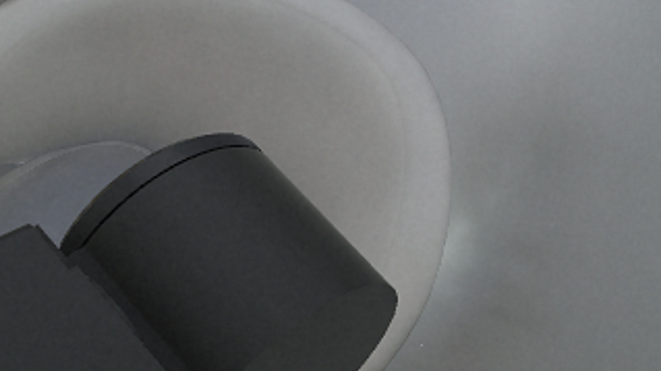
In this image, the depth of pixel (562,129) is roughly 270 cm.
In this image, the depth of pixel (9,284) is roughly 44 cm.
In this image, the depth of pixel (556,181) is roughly 258 cm.
